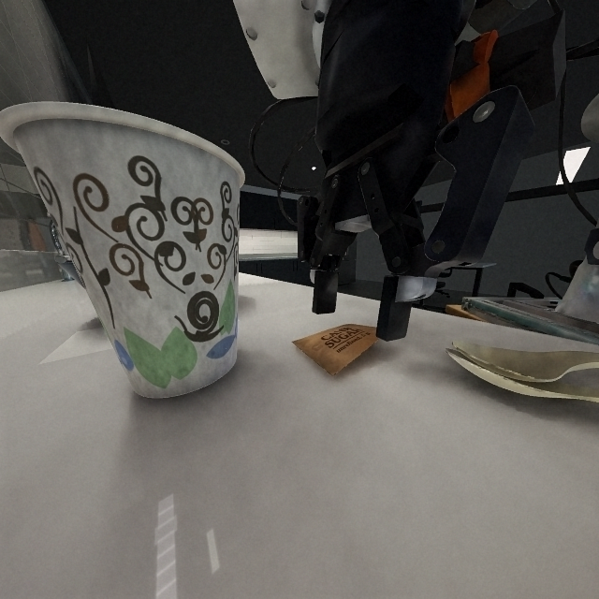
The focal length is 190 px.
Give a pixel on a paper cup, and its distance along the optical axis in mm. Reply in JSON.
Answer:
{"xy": [144, 291], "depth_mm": 77}

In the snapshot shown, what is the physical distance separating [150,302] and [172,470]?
0.062 metres

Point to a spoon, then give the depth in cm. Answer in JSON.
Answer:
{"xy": [537, 364], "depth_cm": 10.0}

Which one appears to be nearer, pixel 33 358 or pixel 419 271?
pixel 419 271

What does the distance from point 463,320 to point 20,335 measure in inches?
17.20

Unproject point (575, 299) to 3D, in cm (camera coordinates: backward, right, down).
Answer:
(-31.3, 45.7, -0.1)

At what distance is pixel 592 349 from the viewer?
130 mm

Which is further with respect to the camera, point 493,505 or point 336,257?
point 336,257

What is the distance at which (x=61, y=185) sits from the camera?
0.063 metres

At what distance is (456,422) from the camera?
0.078 m

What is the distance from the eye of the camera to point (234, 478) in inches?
2.39

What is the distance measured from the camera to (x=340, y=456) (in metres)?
0.067

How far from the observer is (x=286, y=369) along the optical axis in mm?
118

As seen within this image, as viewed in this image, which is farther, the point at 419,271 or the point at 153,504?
the point at 419,271

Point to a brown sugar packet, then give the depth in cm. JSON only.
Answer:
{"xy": [337, 340], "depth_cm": 13.4}

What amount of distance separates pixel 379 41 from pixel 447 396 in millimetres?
168

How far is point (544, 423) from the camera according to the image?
7.7cm

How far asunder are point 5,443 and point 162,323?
7.3 cm

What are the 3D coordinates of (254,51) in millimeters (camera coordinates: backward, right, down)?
(-127, -31, -167)

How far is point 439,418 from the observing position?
0.263 feet
